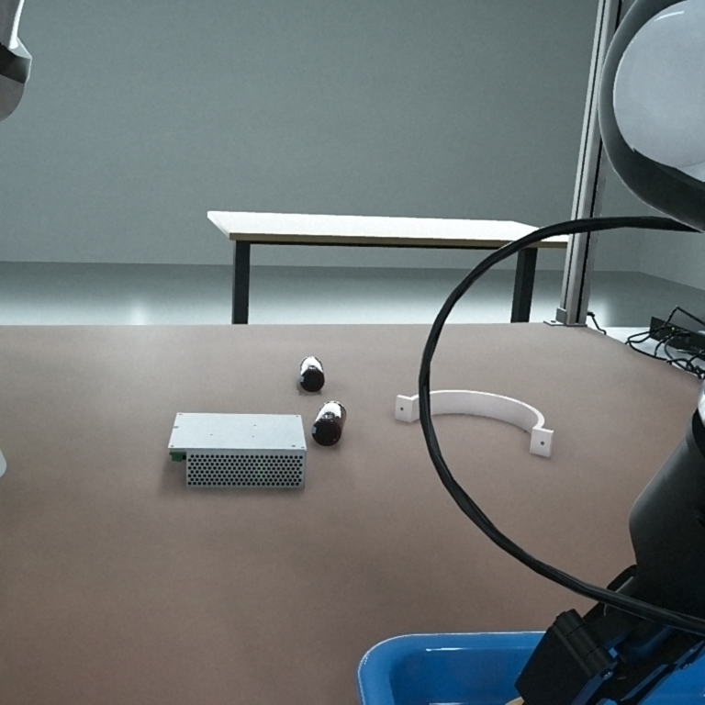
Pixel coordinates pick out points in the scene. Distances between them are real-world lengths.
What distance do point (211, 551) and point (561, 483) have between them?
37.0 centimetres

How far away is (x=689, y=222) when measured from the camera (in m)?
0.274

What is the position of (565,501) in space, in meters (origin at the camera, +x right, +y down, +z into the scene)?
(0.206, 0.144, 0.779)

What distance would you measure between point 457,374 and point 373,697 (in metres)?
0.783

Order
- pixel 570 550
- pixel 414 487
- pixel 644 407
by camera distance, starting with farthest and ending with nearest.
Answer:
1. pixel 644 407
2. pixel 414 487
3. pixel 570 550

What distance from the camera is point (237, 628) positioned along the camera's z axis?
1.801 feet

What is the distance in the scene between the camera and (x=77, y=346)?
47.57 inches

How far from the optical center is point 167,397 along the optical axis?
1.008 meters

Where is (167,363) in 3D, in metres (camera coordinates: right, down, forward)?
(-0.264, 0.015, 1.153)

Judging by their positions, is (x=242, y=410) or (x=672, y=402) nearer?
(x=242, y=410)

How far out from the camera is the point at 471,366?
4.042 feet

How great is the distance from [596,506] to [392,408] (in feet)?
1.039

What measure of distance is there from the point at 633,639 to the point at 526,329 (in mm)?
1225

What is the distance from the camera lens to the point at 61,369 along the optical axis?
1.093m

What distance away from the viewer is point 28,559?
2.029 feet

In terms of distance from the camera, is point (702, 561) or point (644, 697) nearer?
point (702, 561)

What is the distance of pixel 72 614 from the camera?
21.77 inches
